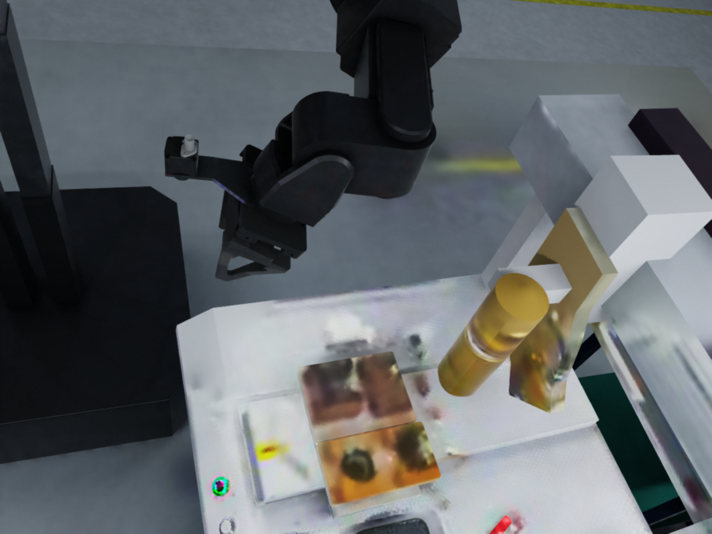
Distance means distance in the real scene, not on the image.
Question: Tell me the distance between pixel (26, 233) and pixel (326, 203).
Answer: Roughly 1.19 meters in a straight line.

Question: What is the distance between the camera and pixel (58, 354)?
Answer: Roughly 1.27 meters from the viewpoint.

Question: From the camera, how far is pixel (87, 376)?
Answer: Roughly 1.26 meters from the viewpoint.

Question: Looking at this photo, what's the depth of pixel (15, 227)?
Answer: Estimated at 1.21 meters.

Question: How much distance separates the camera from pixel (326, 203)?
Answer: Roughly 0.50 meters.

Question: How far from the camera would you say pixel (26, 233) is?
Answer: Estimated at 1.42 meters.

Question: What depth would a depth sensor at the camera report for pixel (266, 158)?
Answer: 0.50 meters, roughly.

